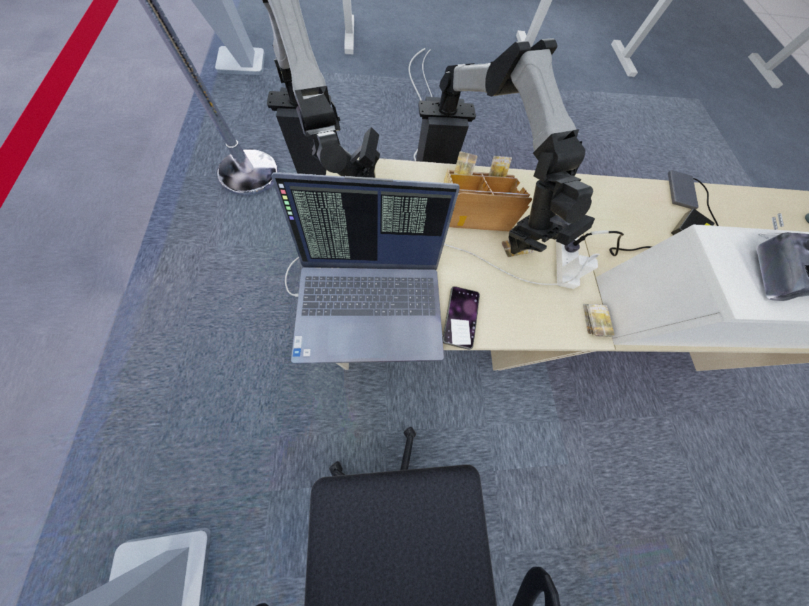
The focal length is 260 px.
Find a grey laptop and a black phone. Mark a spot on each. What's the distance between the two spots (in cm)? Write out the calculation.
Grey laptop: at (354, 230), depth ≈ 57.6 cm
Black phone: at (457, 311), depth ≈ 65.8 cm
Offset in the image plane ≈ 31.0 cm
Depth offset = 65.8 − 57.6 = 8.2 cm
Total distance = √(offset in the image plane² + depth offset²) = √(31.0² + 8.2²) = 32.1 cm
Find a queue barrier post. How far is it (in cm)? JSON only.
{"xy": [245, 165], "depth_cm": 155.5}
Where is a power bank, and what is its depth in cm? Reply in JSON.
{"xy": [685, 199], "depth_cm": 86.8}
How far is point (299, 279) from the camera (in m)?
1.435
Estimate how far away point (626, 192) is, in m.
0.874
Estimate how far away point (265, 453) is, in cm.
114.6
